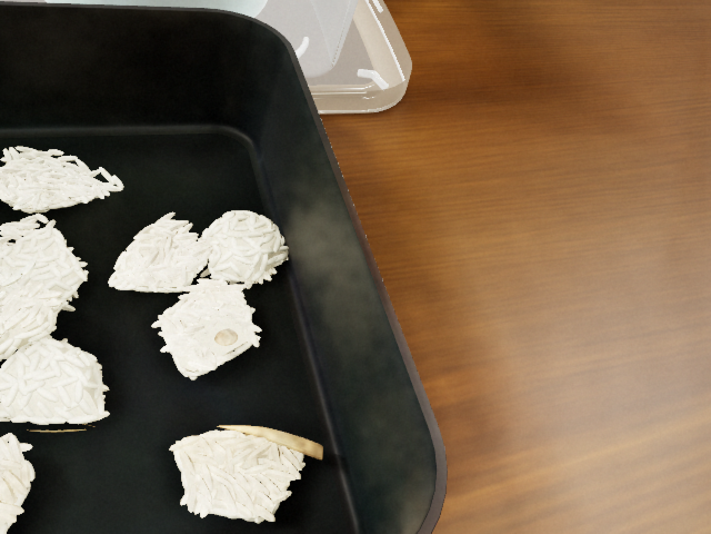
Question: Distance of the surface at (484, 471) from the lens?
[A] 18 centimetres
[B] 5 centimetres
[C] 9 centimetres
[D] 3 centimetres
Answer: A

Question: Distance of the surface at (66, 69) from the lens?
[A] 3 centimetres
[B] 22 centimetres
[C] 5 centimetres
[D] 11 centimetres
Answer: B

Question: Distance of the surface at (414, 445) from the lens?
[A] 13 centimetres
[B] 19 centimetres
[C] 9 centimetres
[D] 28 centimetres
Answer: A

